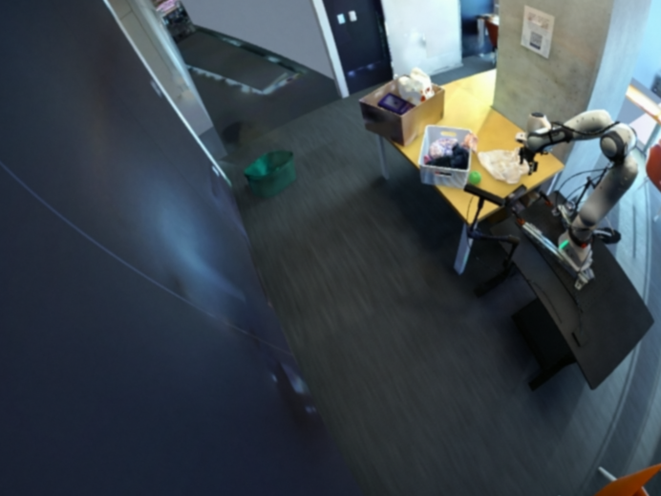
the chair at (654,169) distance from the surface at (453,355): 8.6 ft
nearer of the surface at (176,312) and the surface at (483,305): the surface at (176,312)
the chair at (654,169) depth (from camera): 4.5 ft
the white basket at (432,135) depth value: 5.6 ft
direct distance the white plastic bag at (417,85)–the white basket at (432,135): 1.1 ft
